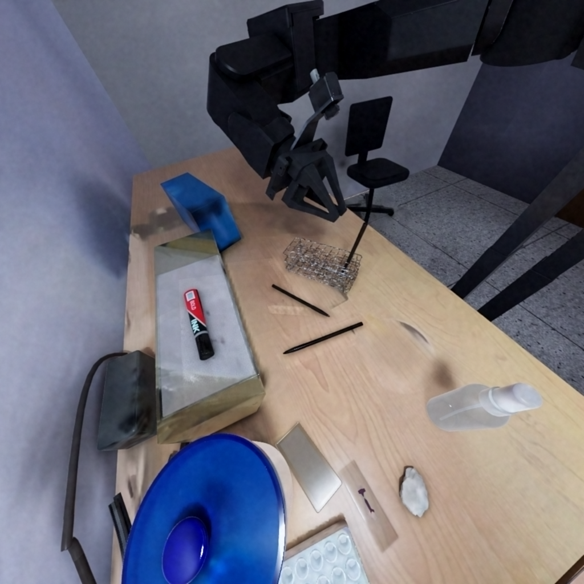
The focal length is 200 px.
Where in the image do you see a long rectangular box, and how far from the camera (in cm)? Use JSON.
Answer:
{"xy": [192, 386], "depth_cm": 26.1}

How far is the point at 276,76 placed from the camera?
310mm

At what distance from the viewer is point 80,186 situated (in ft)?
1.623

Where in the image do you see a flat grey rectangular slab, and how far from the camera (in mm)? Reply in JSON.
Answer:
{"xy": [316, 468], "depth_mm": 256}

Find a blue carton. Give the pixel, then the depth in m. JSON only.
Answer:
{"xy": [197, 197], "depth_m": 0.474}

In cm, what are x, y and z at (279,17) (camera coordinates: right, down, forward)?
(-1.8, -41.1, 30.1)

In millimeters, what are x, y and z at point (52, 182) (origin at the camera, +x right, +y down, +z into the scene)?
(-486, -222, 407)

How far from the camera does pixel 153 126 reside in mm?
1274

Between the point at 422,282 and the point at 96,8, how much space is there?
1.814 m

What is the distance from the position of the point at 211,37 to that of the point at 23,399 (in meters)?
1.796

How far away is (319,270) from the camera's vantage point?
46.5 cm

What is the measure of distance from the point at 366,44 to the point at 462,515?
0.701 metres

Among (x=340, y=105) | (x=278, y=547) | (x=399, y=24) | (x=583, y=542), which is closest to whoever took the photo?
(x=278, y=547)

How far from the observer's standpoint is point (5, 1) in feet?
1.719

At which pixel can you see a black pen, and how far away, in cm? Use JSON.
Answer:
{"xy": [287, 352], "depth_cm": 35.3}

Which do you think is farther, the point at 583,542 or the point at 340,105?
the point at 340,105

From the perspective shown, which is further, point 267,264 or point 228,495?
point 267,264

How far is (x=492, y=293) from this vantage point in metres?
1.470

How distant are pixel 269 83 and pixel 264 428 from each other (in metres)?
0.518

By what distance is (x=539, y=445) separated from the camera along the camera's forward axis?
25.5 cm

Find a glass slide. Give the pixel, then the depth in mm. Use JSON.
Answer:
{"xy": [359, 495], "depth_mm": 244}

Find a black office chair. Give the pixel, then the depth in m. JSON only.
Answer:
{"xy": [379, 170], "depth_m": 1.710}

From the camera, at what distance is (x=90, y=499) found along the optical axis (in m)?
0.241
